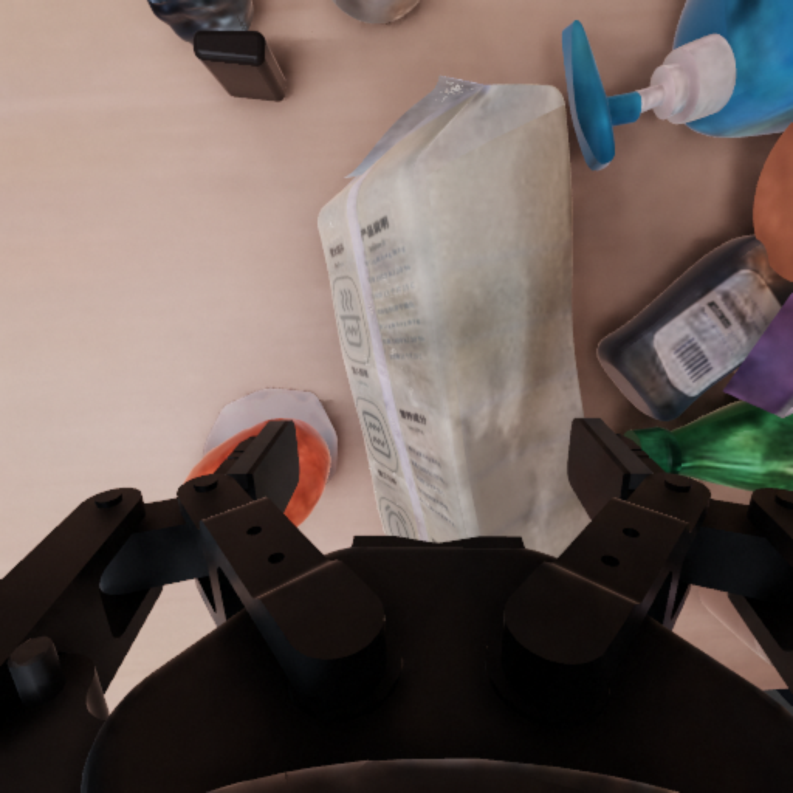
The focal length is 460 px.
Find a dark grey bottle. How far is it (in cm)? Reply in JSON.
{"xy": [727, 279], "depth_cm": 24.7}
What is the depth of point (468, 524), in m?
0.190
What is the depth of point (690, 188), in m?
0.274
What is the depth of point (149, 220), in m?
0.272
